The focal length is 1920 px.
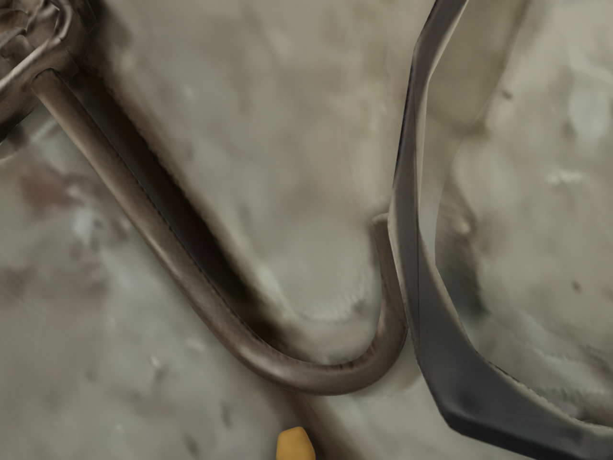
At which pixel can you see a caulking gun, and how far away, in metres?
(62, 42), 0.485 metres

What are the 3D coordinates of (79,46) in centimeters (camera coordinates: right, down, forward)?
(-5.9, -4.7, 49.5)

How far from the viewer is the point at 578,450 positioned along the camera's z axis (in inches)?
17.69

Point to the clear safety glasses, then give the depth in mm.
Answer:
[448, 67], 486 mm

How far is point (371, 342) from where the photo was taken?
0.482 metres

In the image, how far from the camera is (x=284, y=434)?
49.2 cm

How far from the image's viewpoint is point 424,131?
1.521 ft

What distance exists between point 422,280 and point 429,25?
0.206 ft

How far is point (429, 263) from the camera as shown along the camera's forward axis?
45.6cm

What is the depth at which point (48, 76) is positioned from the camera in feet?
1.594

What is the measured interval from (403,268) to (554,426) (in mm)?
51

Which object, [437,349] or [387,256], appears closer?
[437,349]

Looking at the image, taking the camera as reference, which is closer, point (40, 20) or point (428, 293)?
point (428, 293)

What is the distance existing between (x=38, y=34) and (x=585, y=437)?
0.174 m

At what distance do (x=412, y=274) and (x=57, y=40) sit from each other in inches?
4.25

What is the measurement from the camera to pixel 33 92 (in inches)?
19.38

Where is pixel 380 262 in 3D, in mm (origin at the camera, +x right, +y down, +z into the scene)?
(19, 9, 496)

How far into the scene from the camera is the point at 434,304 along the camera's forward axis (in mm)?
455
